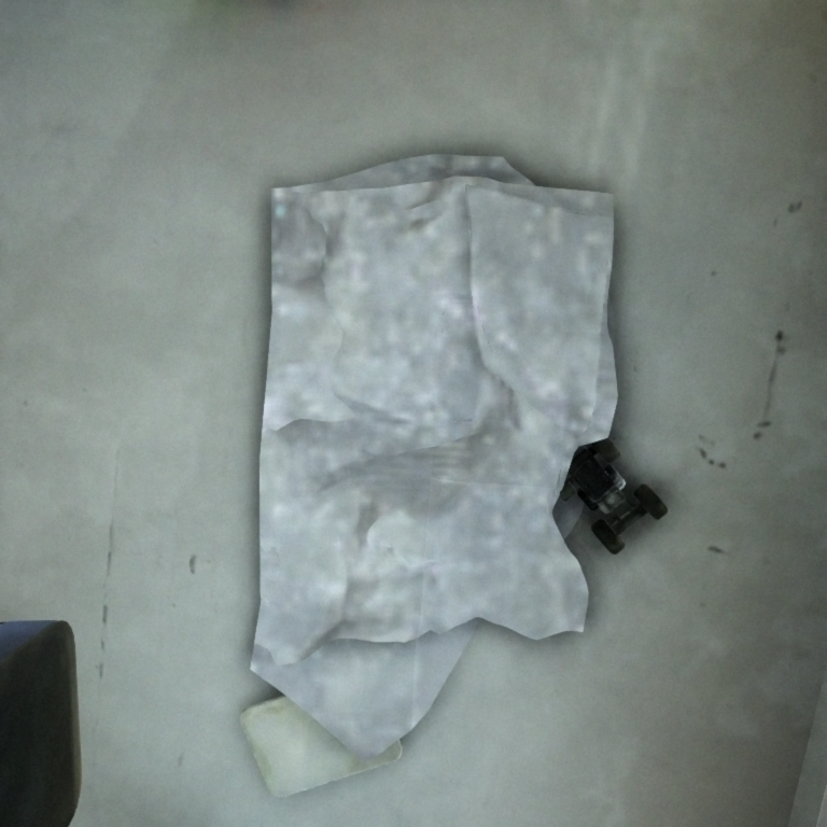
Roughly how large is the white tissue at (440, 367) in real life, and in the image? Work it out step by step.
Actual size: about 19.2 cm
Endpoints: (425, 713), (450, 155)
Apparent size = sqrt((450 - 425)^2 + (713 - 155)^2) = 559 px
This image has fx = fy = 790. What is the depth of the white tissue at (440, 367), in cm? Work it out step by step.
Distance from the camera = focal length * actual size / apparent size = 790 * 19.2 / 559 = 27.1 cm
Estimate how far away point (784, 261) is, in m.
0.260
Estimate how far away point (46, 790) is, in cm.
7.7
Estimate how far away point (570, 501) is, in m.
0.272
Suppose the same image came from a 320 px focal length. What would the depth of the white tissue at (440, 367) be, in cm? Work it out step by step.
Distance from the camera = focal length * actual size / apparent size = 320 * 19.2 / 559 = 11.0 cm
